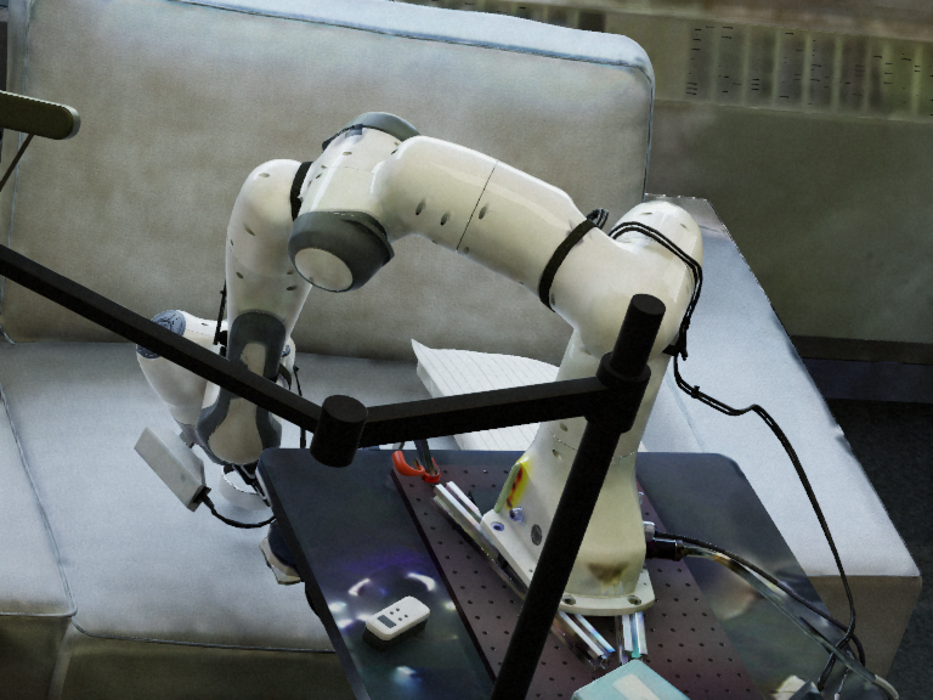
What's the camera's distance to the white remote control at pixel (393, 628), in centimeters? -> roughly 367 cm
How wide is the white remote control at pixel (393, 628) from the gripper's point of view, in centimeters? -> roughly 4 cm
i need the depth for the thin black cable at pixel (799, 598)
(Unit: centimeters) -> roughly 392 cm
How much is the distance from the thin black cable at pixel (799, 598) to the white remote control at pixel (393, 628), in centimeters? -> roughly 52 cm
